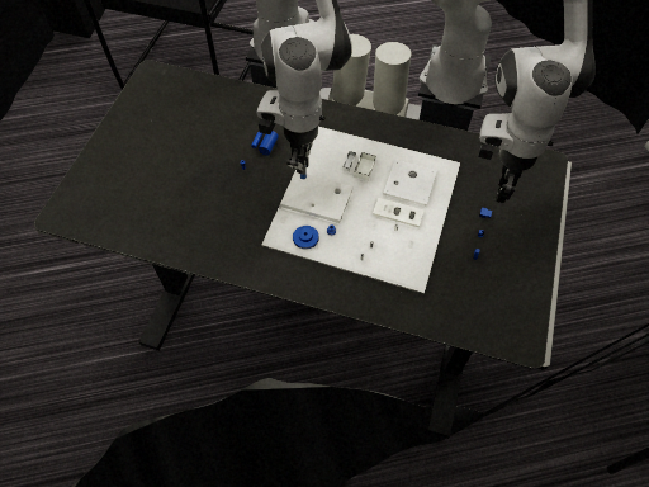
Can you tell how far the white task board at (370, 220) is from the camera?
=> 1.39 m.
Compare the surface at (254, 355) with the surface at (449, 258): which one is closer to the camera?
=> The surface at (449, 258).
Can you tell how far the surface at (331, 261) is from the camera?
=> 1.34 m.
